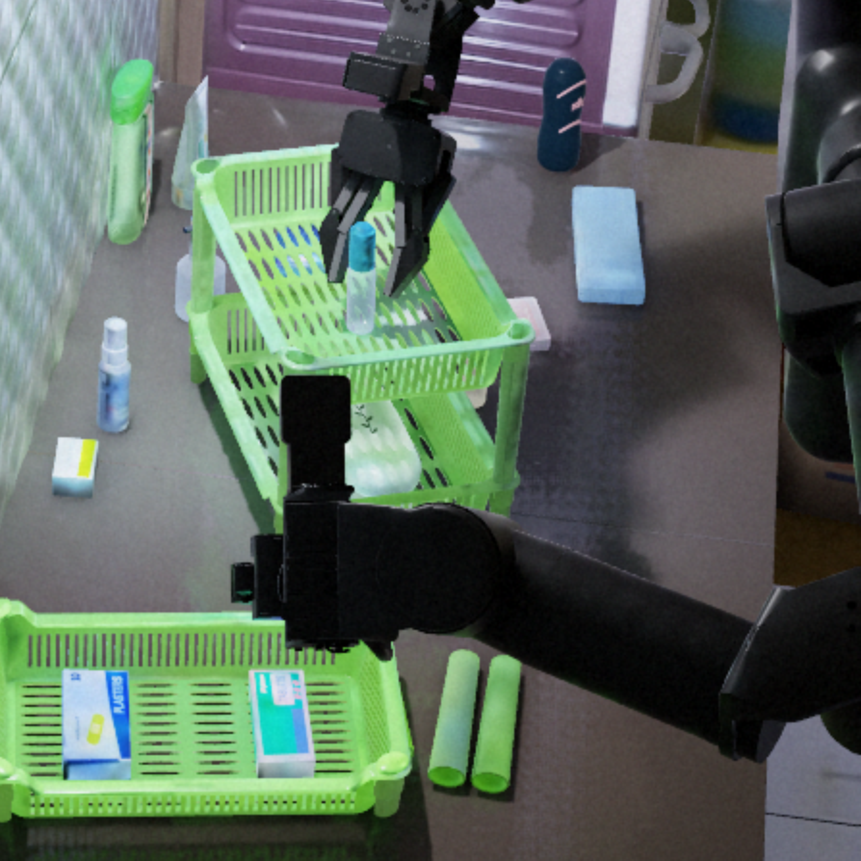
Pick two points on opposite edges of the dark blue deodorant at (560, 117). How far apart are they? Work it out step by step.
True size ≈ 11.2 cm
Opposite edges: (556, 173), (566, 58)
Size in pixels = √((566 − 556)² + (173 − 58)²) = 115 px
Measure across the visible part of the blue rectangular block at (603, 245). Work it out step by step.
True size ≈ 6.0 cm
Opposite edges: (574, 247), (639, 243)
Size in pixels = √((639 − 574)² + (247 − 243)²) = 65 px
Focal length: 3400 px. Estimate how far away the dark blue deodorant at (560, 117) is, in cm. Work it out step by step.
Distance = focal length × true size / size in pixels = 3400 × 11.2 / 115 = 331.1 cm
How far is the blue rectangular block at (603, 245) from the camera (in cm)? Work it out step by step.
Distance = focal length × true size / size in pixels = 3400 × 6.0 / 65 = 313.8 cm
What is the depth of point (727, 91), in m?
3.856
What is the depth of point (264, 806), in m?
2.408
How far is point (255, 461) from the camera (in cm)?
265.0
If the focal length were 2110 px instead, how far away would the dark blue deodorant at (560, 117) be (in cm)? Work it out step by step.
Distance = focal length × true size / size in pixels = 2110 × 11.2 / 115 = 205.5 cm
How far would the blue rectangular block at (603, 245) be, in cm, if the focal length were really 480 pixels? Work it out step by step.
Distance = focal length × true size / size in pixels = 480 × 6.0 / 65 = 44.3 cm
